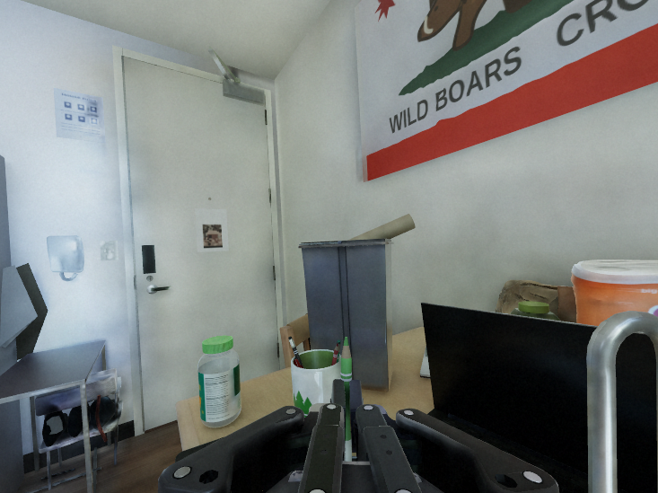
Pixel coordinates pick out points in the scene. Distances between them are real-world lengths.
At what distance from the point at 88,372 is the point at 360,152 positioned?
161.1cm

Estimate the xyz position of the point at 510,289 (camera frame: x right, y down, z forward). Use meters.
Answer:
(0.531, 0.126, 0.787)

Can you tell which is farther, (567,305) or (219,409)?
(567,305)

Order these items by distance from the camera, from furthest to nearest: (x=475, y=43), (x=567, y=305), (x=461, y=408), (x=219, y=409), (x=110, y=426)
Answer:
(x=110, y=426) → (x=475, y=43) → (x=567, y=305) → (x=219, y=409) → (x=461, y=408)

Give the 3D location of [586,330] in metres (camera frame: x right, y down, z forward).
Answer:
(0.330, 0.108, 0.342)

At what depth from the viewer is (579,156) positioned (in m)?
0.70

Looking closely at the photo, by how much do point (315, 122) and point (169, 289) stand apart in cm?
145.1

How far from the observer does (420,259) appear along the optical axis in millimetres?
1135

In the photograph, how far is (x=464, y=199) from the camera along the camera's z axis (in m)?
0.96

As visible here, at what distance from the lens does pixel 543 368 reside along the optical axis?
386 millimetres

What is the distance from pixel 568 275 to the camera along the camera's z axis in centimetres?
72.4

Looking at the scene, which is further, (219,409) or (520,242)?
(520,242)

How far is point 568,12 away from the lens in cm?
70.2

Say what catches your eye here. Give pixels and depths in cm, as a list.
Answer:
- container (219, 365): 54.1 cm
- black shoe (50, 433): 130.6 cm

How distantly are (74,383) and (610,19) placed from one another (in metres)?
2.06

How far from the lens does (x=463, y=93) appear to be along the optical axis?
0.94 m

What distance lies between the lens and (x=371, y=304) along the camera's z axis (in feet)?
2.10
